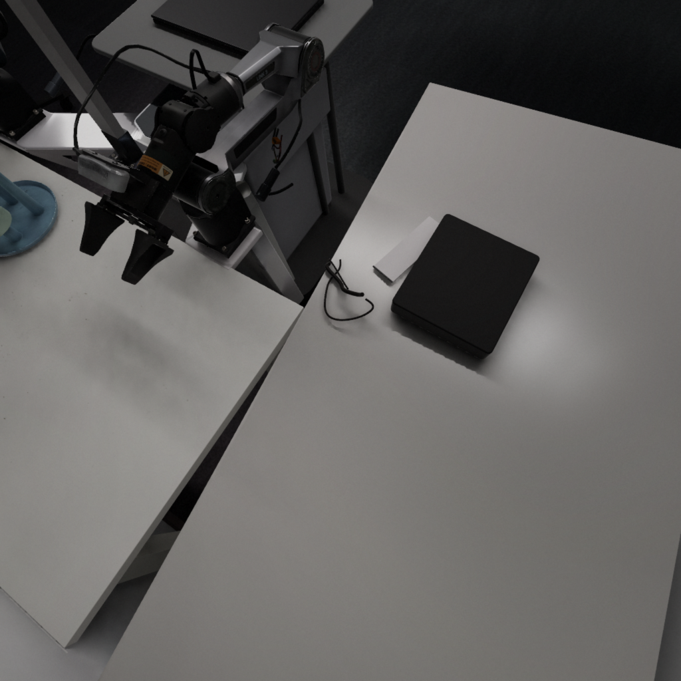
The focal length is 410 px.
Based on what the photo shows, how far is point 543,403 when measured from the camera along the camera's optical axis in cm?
63.8

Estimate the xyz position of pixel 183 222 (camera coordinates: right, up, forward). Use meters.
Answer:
(-0.454, 0.341, 1.179)

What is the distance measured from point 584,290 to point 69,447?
89.2 cm

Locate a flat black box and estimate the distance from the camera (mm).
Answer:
(470,303), 661 mm

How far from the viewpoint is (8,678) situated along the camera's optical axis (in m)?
0.465

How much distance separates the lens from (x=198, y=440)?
0.640 m

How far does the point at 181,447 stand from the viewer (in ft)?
2.095

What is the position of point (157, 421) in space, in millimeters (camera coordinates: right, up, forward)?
(-293, -130, 656)

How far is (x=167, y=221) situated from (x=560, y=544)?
1.268 m

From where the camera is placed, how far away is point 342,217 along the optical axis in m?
1.456

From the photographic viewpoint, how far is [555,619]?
536mm

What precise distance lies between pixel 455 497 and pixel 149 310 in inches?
23.51

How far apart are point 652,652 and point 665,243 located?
0.633 m

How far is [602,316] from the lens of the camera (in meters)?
0.685

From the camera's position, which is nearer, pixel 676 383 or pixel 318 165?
pixel 676 383

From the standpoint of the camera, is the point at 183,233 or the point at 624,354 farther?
the point at 183,233

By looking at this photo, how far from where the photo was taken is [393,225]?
770mm

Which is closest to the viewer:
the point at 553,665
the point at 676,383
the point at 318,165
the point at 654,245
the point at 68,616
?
the point at 553,665
